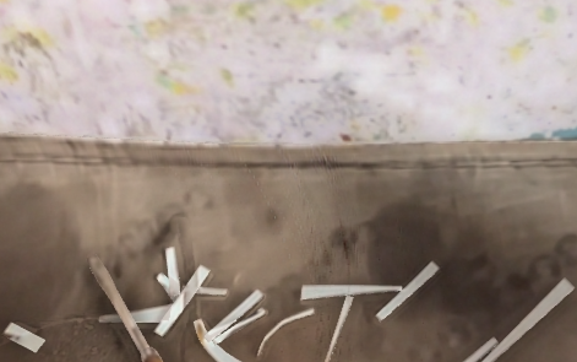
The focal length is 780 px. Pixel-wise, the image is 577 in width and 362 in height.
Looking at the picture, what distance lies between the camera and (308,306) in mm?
271

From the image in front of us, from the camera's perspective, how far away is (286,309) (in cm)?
27.0

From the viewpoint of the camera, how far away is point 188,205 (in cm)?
29.1

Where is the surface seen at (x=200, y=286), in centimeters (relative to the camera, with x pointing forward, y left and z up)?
(27.8, 3.1, -3.7)

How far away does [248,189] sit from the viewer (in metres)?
0.291

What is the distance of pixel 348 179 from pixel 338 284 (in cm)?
3.9

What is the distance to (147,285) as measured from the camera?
280 millimetres

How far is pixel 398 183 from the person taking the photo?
289 mm

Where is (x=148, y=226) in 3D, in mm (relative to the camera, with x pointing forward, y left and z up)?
(290, 51, -17)

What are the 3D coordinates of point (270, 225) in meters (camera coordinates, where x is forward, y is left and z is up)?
(0.288, 0.007, -0.016)

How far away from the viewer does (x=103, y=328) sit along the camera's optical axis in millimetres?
269

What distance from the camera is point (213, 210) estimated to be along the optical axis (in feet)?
0.952

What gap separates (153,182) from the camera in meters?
0.292
